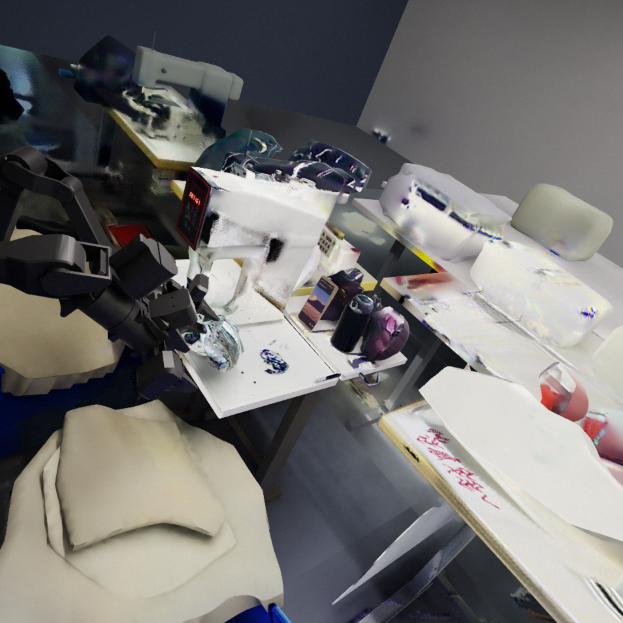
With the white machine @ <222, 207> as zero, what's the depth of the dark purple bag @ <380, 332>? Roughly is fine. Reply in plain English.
The range offset of the dark purple bag @ <380, 332> beyond the white machine @ <222, 207> is 32 cm.
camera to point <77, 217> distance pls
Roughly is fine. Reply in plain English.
Looking through the camera, point <77, 217> is about 94 cm away.
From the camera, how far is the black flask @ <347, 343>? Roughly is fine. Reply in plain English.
From the viewpoint of this photo, the black flask @ <347, 343> is 145 cm away.
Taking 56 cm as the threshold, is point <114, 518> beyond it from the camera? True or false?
true
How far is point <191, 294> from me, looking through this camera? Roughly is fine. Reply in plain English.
Looking through the camera, point <191, 294> is about 104 cm away.
